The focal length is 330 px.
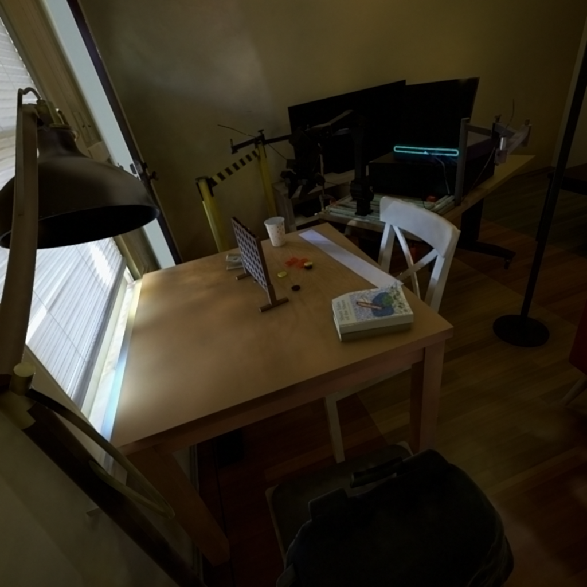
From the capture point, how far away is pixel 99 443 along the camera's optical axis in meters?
0.273

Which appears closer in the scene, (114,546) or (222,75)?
(114,546)

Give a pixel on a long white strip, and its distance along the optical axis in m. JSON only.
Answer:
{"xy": [335, 250], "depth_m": 1.364}

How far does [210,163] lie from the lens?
2.789 meters

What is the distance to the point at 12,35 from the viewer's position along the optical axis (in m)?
1.050

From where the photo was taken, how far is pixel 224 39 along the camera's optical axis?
95.07 inches

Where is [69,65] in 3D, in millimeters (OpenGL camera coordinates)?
(-987, 1004, -1463)

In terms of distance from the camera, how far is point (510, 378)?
1.590 meters

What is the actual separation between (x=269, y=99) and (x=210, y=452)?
8.467 ft

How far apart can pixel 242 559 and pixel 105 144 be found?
1.872 m

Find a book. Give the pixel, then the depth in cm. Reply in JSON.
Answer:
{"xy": [353, 336], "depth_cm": 89.7}

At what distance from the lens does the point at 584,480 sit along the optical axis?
1190 mm

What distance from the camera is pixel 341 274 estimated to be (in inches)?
47.31

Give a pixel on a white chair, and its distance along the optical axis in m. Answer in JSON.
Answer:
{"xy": [441, 239], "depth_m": 1.039}

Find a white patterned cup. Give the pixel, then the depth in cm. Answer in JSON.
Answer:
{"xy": [276, 224], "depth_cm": 142.4}

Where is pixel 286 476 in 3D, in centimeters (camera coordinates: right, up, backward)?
(-2.7, -76.2, -138.2)

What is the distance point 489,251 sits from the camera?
231.2cm

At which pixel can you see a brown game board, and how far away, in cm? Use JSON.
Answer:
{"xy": [251, 259], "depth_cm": 112.0}

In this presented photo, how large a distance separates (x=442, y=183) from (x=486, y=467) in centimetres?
122.2

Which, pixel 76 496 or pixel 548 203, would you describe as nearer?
pixel 76 496

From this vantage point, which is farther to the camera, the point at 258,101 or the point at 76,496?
the point at 258,101

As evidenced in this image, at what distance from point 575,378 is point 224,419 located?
1.633 m
